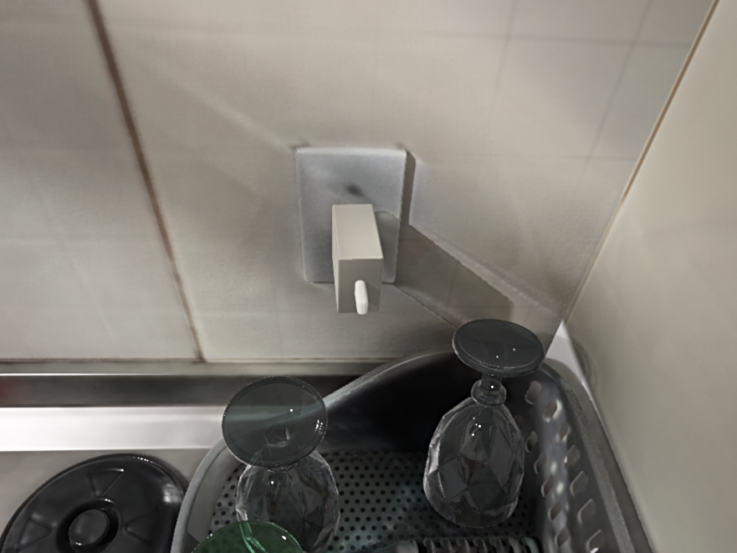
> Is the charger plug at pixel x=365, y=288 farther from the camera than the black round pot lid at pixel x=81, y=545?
Nope.
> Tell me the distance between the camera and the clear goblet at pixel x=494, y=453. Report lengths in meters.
0.385
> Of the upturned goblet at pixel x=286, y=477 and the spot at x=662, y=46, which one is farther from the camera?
upturned goblet at pixel x=286, y=477
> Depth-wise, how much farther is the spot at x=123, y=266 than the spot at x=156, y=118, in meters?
0.079
